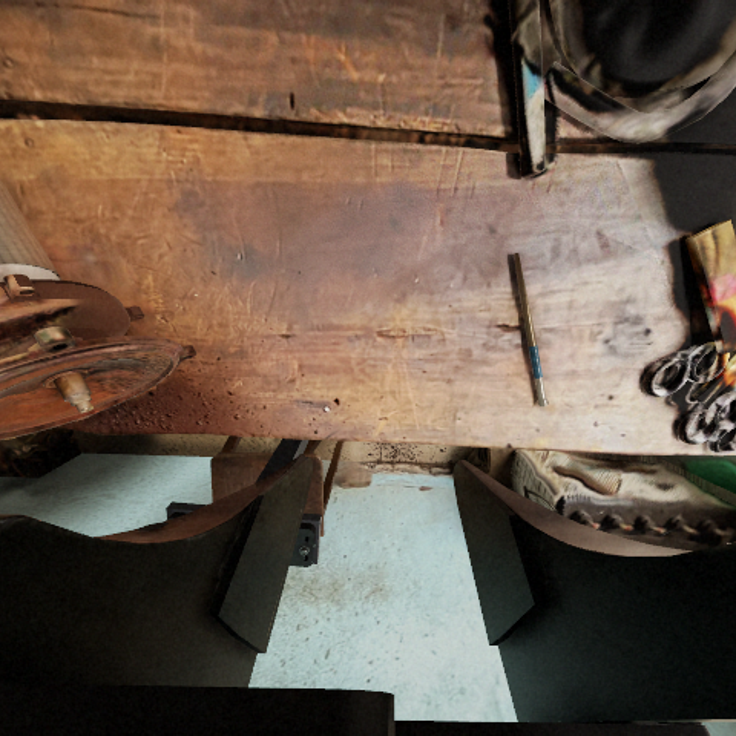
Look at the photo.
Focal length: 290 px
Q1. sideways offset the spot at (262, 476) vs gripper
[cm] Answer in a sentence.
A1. Seen from the wrist camera, the spot at (262, 476) is offset from the fingertips by 21.4cm left.

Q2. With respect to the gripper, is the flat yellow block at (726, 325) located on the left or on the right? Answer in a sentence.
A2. To line up with the flat yellow block, the gripper must shift right.

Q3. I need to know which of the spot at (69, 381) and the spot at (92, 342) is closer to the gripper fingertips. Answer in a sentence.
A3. The hand is nearer to either the spot at (69, 381) or the spot at (92, 342), and that one is the spot at (92, 342).

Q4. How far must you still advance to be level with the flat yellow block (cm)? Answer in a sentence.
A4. In the pointing direction, the distance still to close between the jaws and the flat yellow block is 20.7cm.

